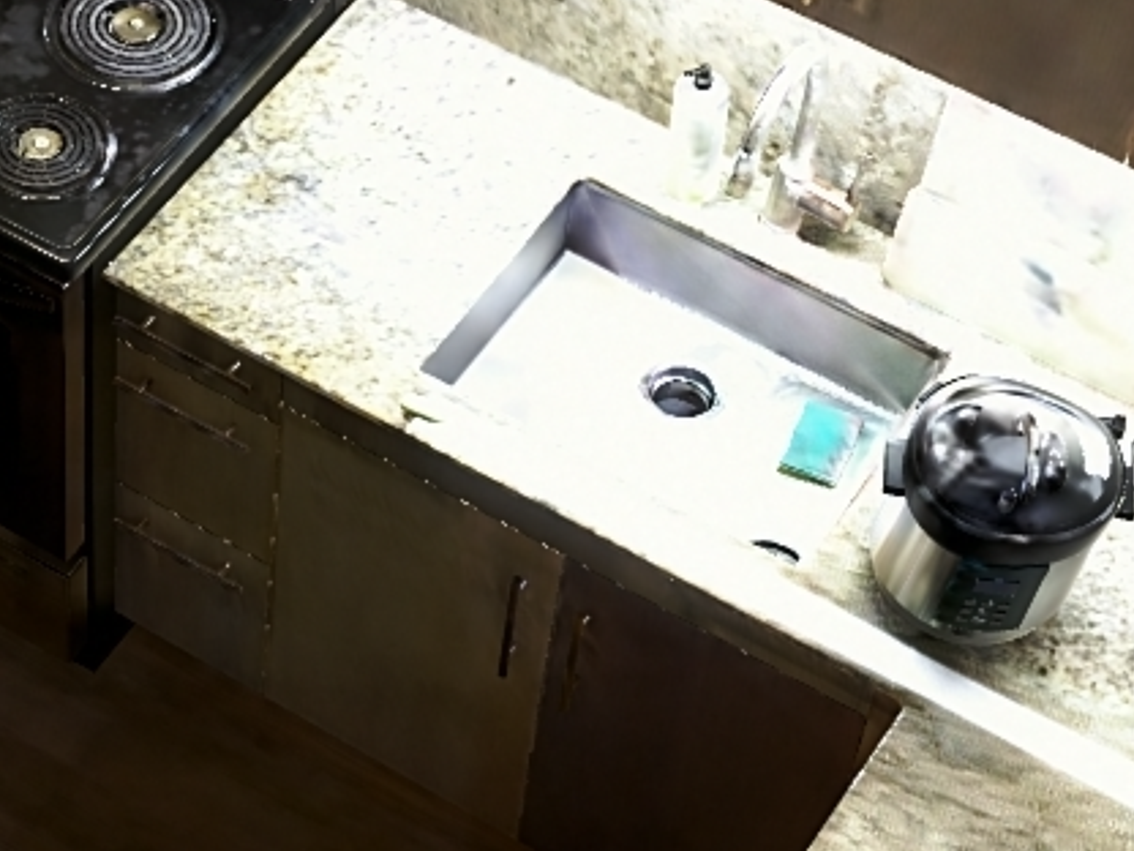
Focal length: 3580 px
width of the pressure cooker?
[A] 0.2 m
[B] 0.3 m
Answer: B
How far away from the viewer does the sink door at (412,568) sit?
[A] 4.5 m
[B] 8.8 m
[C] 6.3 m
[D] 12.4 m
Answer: A
